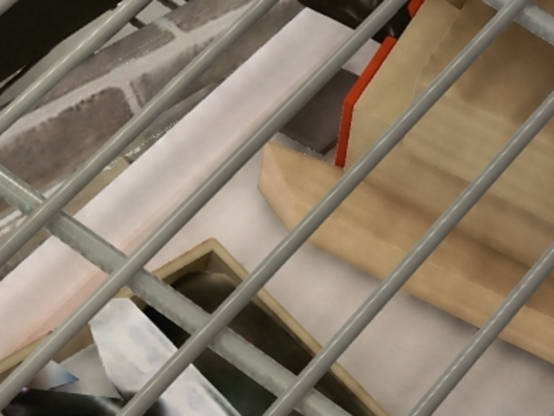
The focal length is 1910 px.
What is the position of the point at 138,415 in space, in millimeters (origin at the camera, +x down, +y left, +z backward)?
(37, 25, -339)

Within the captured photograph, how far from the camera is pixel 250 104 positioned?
892 mm

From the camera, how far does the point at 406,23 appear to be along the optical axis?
82.6cm

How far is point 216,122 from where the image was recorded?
2.901ft

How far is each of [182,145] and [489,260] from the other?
152 millimetres

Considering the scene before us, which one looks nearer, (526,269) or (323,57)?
(526,269)

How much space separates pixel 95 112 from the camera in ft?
3.40

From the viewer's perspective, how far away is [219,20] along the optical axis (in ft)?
3.52

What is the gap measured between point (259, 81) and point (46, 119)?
17.1cm

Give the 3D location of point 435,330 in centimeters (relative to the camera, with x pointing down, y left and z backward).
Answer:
(5.4, -7.0, -85.0)

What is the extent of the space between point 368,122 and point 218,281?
9.2cm

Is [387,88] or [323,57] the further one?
[323,57]

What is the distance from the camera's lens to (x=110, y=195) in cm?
85.5

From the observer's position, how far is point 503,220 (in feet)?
2.65

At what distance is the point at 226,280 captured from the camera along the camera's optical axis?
31.15 inches

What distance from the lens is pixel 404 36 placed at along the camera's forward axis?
0.82 m

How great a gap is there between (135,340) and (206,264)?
6.1cm

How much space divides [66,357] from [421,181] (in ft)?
0.56

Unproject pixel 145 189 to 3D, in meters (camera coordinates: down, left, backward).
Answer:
(-0.008, 0.059, -0.859)

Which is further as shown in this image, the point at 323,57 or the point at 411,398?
the point at 323,57

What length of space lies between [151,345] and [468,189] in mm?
395
